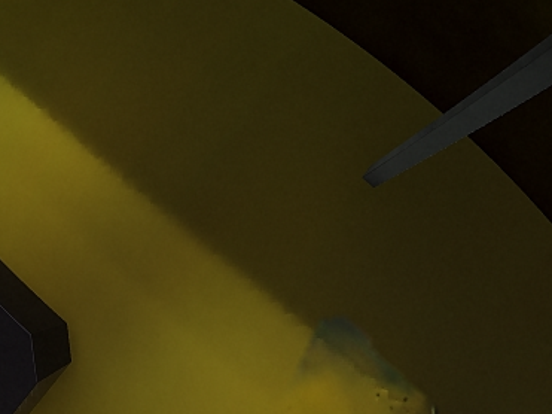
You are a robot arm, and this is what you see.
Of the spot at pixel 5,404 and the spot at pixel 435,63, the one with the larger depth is the spot at pixel 435,63.
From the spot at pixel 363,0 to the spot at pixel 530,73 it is 81.0 centimeters.
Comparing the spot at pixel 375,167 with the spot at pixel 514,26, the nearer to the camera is the spot at pixel 375,167.
